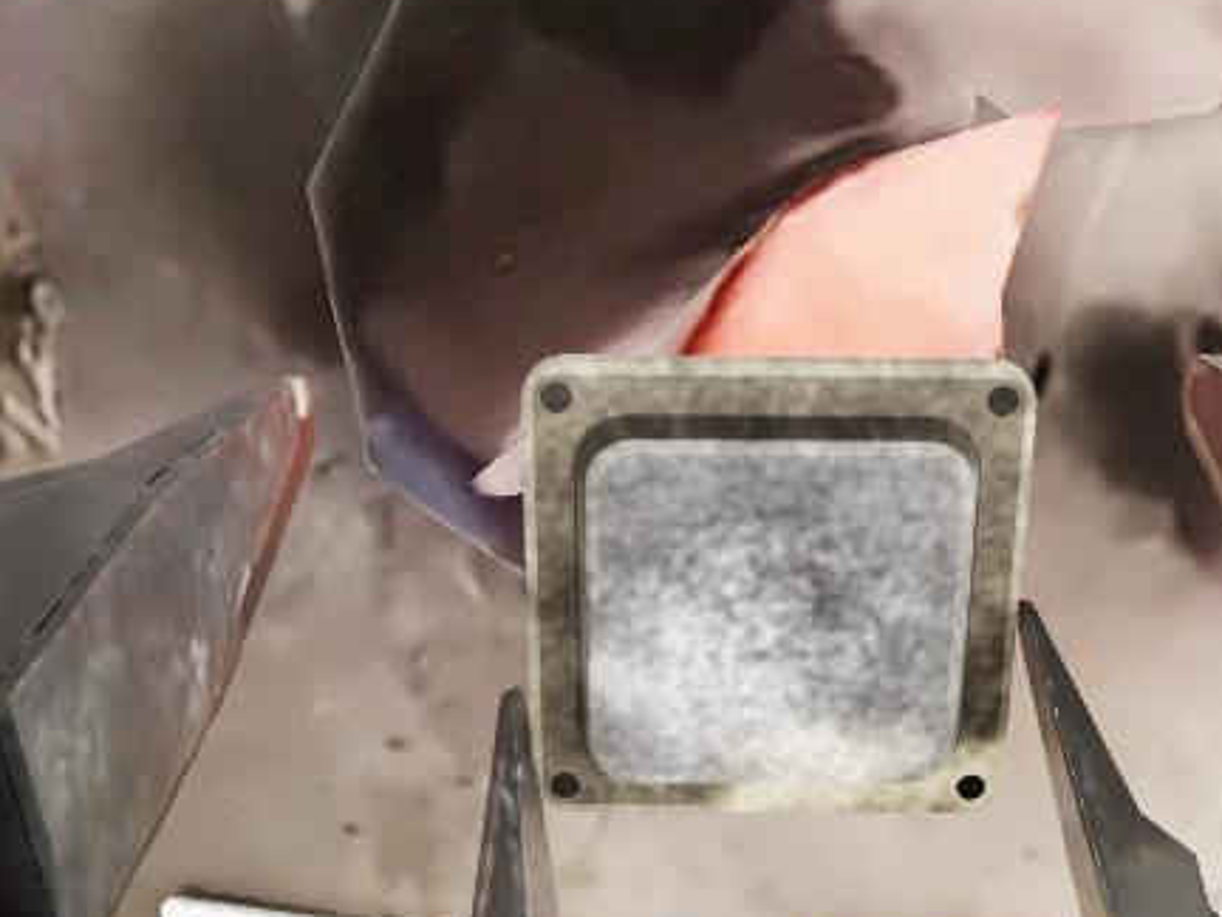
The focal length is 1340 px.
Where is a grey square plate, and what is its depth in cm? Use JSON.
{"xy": [753, 641], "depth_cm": 17.2}
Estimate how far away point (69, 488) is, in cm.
9.6
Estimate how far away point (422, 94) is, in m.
0.29
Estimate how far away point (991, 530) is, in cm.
17.4
